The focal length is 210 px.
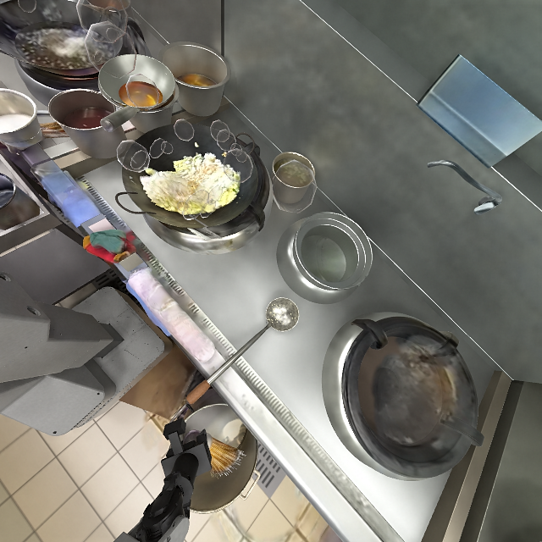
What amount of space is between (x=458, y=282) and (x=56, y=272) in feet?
6.335

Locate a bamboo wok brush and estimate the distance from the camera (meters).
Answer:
(228, 456), 0.680 meters

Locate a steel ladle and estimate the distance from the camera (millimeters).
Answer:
(280, 311), 819 millimeters

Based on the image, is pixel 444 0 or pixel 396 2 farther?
pixel 396 2

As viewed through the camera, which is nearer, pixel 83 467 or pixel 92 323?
pixel 92 323

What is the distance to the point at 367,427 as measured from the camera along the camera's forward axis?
65.9 centimetres

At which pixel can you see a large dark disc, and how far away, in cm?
[401, 392], 84.3 cm

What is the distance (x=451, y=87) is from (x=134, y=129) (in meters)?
1.141

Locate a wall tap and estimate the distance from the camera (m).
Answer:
(485, 201), 0.594 m

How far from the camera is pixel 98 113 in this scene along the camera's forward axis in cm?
80.0

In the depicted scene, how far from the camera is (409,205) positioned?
0.761 meters

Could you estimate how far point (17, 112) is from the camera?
0.662 meters

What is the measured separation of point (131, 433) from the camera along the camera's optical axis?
117.0 cm

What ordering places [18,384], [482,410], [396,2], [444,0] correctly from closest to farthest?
1. [444,0]
2. [396,2]
3. [18,384]
4. [482,410]

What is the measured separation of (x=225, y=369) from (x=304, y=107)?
1.011 metres

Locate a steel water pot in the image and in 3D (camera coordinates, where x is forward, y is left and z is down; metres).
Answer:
(307, 263), at (0.912, -0.163, -0.032)

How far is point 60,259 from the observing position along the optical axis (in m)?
1.151

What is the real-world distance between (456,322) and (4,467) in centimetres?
228.0

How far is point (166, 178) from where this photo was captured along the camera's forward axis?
729mm

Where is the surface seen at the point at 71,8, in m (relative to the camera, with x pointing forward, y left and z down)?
(0.916, 0.885, -1.163)

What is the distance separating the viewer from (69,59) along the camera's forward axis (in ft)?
2.830

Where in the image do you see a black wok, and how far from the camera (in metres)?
(146, 207), 0.675 metres

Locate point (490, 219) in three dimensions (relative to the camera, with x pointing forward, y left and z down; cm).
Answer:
(62.1, -66.1, -15.4)
